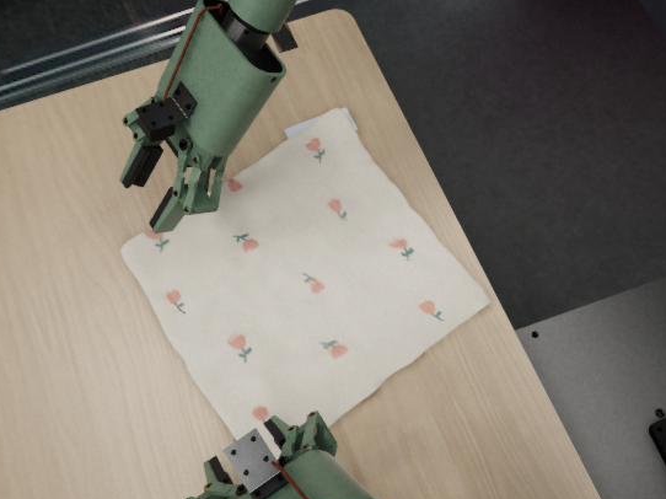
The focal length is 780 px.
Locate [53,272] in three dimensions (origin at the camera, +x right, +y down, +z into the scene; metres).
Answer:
(-0.279, 0.023, 0.776)

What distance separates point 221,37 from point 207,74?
3.4cm

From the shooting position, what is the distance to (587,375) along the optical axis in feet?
3.447

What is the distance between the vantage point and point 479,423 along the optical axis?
0.711 m

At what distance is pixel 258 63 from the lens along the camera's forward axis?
61.8cm

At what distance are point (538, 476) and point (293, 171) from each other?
386 mm

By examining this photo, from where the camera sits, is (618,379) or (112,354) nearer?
(112,354)

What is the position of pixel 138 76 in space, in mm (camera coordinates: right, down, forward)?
(-219, -194, 876)

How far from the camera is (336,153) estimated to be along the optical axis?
82.9cm

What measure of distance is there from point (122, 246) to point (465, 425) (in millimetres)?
381

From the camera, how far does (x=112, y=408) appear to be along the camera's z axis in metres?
0.718

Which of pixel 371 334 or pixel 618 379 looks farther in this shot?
pixel 618 379

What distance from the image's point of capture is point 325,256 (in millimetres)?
778

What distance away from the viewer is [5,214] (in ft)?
2.635

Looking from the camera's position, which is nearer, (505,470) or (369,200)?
(505,470)

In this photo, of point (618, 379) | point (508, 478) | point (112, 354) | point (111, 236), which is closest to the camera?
point (508, 478)

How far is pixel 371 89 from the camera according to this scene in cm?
86.8

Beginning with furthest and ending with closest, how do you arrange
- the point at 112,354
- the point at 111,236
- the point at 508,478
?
the point at 111,236 > the point at 112,354 > the point at 508,478

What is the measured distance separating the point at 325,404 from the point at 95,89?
44.0 centimetres

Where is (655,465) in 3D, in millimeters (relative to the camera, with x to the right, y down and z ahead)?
(417, 279, 1000)

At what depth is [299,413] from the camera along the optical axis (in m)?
0.711

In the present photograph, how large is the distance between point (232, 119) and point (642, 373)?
70.6cm

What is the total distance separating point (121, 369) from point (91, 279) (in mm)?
100
